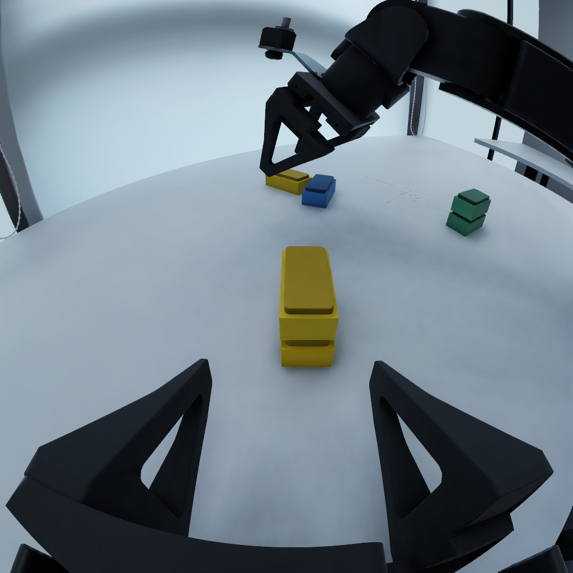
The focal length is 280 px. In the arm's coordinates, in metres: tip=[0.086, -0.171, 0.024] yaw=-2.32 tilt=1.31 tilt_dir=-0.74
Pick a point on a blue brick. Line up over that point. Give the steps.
Blue brick: pixel (325, 187)
Spot straight below the gripper: (290, 419)
Error right in the image ≈ 0.042 m
Error up in the image ≈ 0.271 m
Image right, in the arm's axes = (cos(yaw), sin(yaw)) = (cos(-2.32), sin(-2.32)) = (-0.681, -0.732)
Image up, in the arm's axes = (-sin(yaw), cos(yaw)) = (0.732, -0.681)
Move = error right × image right + error up × image up = 0.042 × (-0.681, -0.732) + 0.271 × (0.732, -0.681) = (0.170, -0.215) m
Goal = tip + move = (0.086, -0.171) + (0.170, -0.215) = (0.256, -0.386) m
Distance to move = √(0.170² + (-0.215)²) = 0.274 m
Lined up to begin with (within 0.02 m)? 0.274 ≥ 0.02, so no
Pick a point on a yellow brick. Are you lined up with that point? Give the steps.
Yellow brick: pixel (297, 305)
Spot straight below the gripper: (290, 419)
Error right in the image ≈ 0.004 m
Error up in the image ≈ 0.043 m
Image right, in the arm's axes = (cos(yaw), sin(yaw)) = (cos(-2.32), sin(-2.32)) = (-0.681, -0.732)
Image up, in the arm's axes = (-sin(yaw), cos(yaw)) = (0.732, -0.681)
Move = error right × image right + error up × image up = 0.004 × (-0.681, -0.732) + 0.043 × (0.732, -0.681) = (0.029, -0.032) m
Goal = tip + move = (0.086, -0.171) + (0.029, -0.032) = (0.115, -0.203) m
Distance to move = √(0.029² + (-0.032)²) = 0.043 m
Lined up (within 0.02 m)? 0.043 ≥ 0.02, so no
